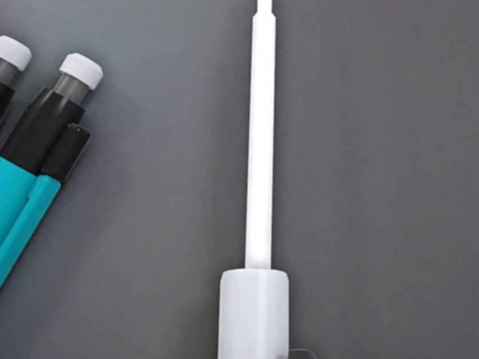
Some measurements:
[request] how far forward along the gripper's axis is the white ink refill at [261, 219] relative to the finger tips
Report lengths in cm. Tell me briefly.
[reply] 1.6 centimetres in the pointing direction.
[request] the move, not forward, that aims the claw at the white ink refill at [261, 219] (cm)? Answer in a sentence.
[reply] That's 0.1 centimetres to the right and 1.7 centimetres up.
